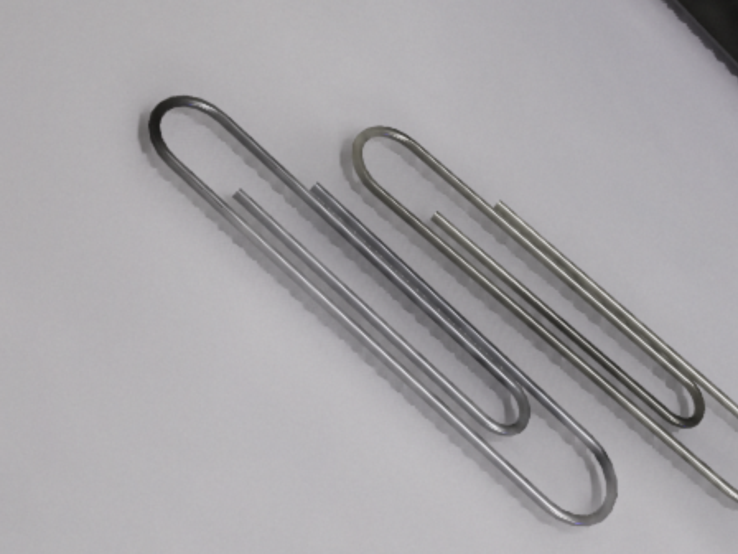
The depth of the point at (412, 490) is 15 cm.
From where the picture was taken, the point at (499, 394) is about 16 cm away.
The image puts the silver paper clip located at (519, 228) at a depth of 17 cm.
